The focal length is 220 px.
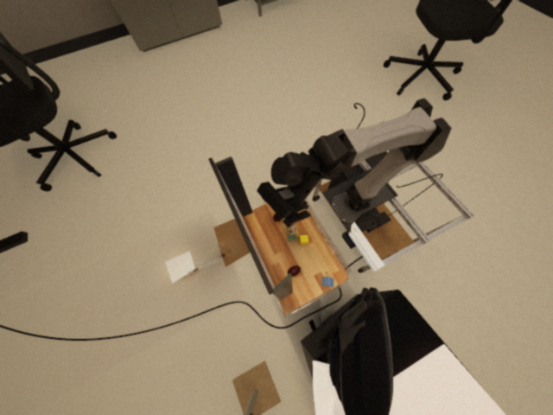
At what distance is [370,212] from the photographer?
84.5 cm

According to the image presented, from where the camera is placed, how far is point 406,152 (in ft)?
1.82

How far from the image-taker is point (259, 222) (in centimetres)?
84.6

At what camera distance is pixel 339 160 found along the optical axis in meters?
0.43

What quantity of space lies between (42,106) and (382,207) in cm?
206.7

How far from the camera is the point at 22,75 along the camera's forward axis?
3.771ft

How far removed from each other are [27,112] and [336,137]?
5.927ft

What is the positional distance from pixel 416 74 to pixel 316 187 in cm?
139.5

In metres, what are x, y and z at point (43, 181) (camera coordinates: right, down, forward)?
(-1.663, -0.182, 1.536)

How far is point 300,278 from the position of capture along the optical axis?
2.476 ft

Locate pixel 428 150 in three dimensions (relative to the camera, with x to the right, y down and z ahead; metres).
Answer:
(0.349, -0.130, 0.495)

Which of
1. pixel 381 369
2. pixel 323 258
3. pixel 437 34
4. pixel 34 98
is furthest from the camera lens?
pixel 437 34

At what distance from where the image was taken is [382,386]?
1.893 ft

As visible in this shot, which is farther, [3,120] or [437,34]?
[437,34]

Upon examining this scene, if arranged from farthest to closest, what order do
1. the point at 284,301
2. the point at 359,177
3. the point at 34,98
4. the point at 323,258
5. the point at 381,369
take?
the point at 34,98 > the point at 359,177 > the point at 323,258 > the point at 284,301 > the point at 381,369

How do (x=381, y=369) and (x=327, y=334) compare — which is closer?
(x=381, y=369)

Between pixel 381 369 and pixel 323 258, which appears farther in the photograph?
pixel 323 258

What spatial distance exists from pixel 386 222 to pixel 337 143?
894 mm

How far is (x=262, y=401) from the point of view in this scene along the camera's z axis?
103.2 centimetres

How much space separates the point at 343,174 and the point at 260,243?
0.51 metres

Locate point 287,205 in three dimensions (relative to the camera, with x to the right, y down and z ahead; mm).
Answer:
(23, -5, 468)

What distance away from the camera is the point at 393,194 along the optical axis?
0.84 m

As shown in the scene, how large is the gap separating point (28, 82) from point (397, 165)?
1.85 metres
